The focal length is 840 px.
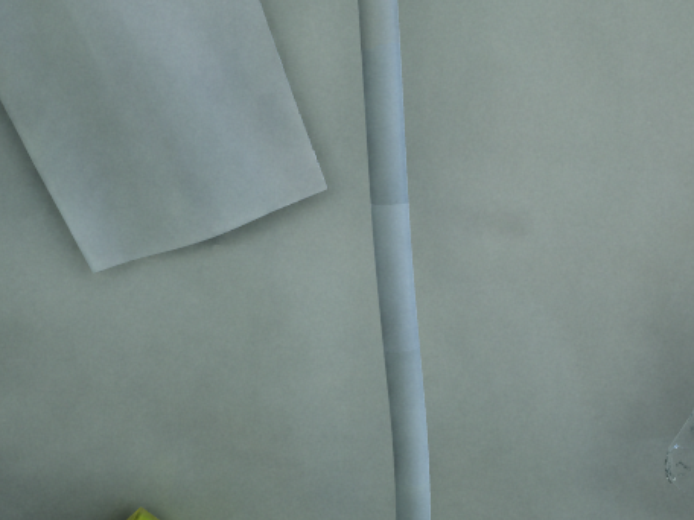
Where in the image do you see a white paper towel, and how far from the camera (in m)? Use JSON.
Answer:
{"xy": [172, 126], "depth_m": 0.255}

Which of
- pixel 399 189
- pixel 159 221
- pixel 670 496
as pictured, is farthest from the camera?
pixel 670 496

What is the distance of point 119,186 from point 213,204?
3.1cm

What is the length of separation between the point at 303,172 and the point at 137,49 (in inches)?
2.36

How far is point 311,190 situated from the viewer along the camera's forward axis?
0.264 m

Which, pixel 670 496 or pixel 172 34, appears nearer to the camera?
pixel 172 34

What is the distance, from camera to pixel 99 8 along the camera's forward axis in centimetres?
24.2

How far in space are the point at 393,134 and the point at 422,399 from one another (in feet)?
0.213

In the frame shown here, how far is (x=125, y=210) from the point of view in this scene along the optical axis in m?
0.269

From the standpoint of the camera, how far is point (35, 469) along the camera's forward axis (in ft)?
1.034

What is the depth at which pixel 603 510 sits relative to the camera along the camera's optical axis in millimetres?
316

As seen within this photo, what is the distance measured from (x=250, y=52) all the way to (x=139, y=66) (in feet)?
0.107

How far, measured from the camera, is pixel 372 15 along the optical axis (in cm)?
18.9

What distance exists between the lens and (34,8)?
0.245 meters

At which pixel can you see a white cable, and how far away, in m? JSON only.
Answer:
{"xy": [388, 253], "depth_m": 0.197}

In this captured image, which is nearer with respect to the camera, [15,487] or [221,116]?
[221,116]

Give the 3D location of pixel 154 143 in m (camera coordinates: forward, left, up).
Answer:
(0.258, 0.058, 0.035)

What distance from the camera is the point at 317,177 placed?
0.861 ft

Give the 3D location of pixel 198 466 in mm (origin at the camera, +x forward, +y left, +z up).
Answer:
(313, 55, -77)
